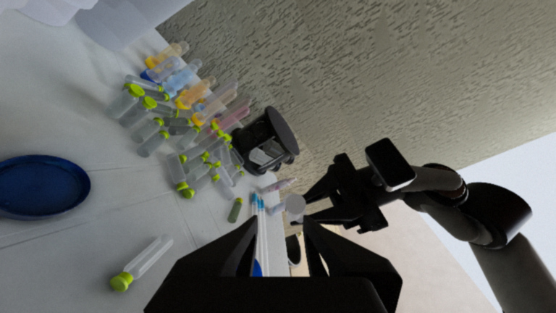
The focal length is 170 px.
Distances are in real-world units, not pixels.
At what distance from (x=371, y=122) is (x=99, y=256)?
0.871 m

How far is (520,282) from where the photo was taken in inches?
7.92

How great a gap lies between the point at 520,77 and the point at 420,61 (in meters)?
0.472

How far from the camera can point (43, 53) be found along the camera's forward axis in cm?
21.9

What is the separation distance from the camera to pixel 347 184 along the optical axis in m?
0.218

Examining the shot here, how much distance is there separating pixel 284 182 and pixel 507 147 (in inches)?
52.26

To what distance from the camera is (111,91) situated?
0.899ft

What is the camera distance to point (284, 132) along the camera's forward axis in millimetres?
535

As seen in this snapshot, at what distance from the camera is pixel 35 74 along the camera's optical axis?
0.661 ft

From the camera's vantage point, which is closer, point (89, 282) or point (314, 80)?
point (89, 282)

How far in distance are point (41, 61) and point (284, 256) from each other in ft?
1.858

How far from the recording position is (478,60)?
64.0 centimetres

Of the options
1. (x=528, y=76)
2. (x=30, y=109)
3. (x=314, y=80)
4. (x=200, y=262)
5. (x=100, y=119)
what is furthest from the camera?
(x=528, y=76)

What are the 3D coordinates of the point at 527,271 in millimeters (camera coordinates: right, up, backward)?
(283, -130, -197)

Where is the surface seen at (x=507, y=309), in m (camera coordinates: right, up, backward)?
(0.295, -0.197, -0.223)

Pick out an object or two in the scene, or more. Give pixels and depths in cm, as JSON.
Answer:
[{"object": "short tube", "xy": [192, 97], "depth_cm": 38.6}, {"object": "upturned clear tube", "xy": [171, 64], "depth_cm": 33.3}, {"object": "tall tube", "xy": [226, 98], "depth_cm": 39.3}, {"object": "blue lid", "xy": [22, 199], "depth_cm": 15.1}, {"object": "black round rack", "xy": [271, 118], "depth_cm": 48.9}]

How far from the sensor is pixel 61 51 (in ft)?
0.780

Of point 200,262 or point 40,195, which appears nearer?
point 200,262
